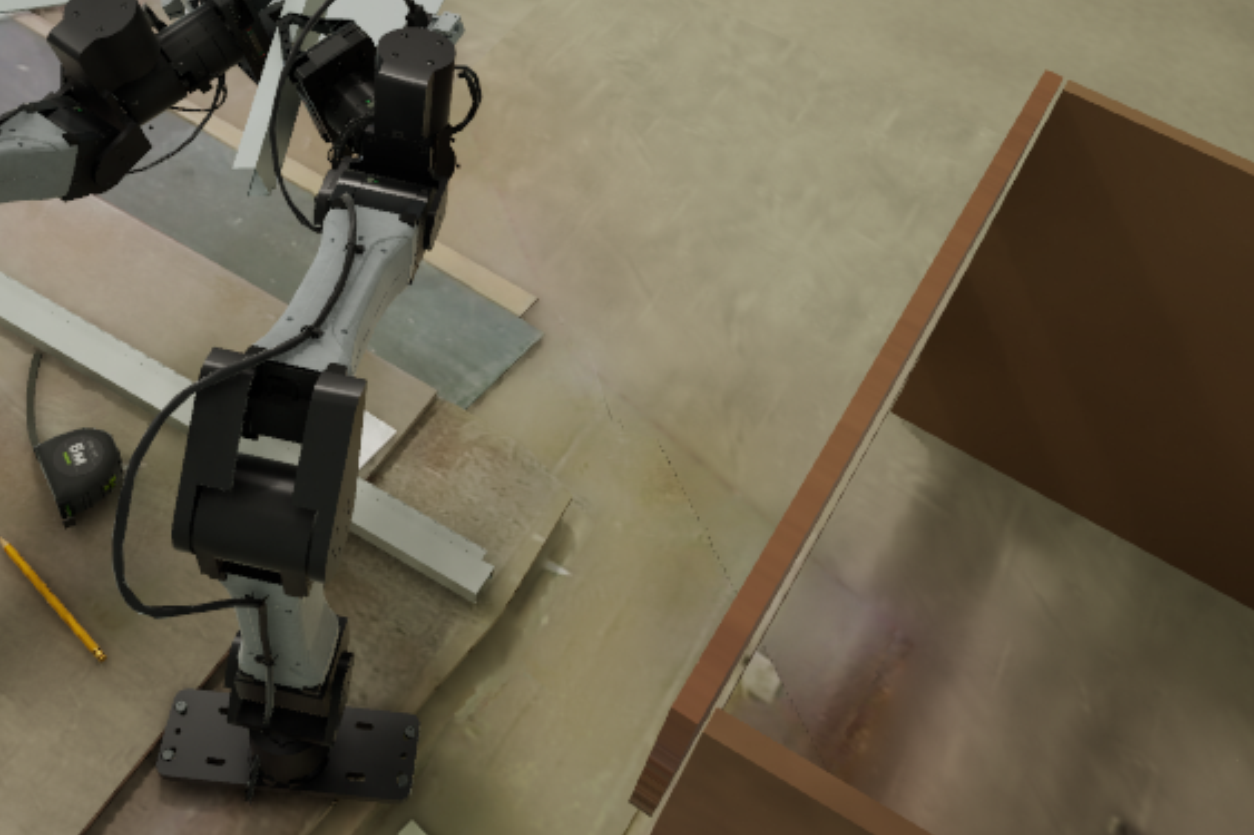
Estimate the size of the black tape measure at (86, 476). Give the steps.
True size ≈ 6.9 cm
Opposite edges: (69, 432), (97, 502)
Size in pixels = sqrt((97 - 69)^2 + (502 - 432)^2) = 75 px
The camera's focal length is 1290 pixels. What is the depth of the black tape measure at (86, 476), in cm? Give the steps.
Depth = focal length * true size / size in pixels = 1290 * 6.9 / 75 = 118.7 cm
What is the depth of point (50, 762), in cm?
100.4
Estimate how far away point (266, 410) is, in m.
0.742
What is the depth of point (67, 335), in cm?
125.3
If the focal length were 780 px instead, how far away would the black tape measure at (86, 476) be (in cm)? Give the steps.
Depth = focal length * true size / size in pixels = 780 * 6.9 / 75 = 71.8 cm
